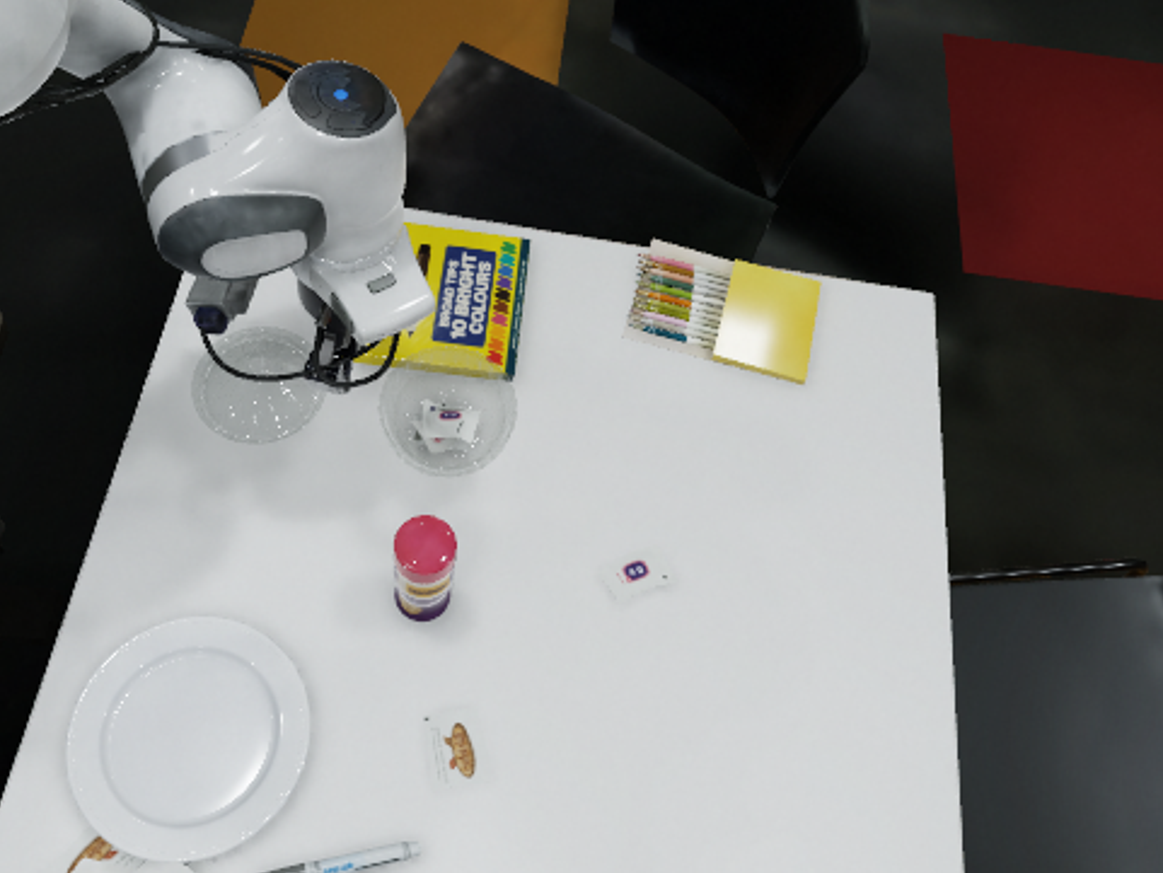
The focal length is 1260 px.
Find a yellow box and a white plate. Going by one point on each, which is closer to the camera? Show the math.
Yellow box: at (758, 318), depth ~ 126.1 cm
White plate: at (175, 736), depth ~ 100.7 cm
Compare the depths: 100.7 < 126.1
Answer: white plate
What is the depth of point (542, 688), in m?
1.05
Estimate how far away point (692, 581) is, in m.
1.12
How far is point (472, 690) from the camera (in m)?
1.05
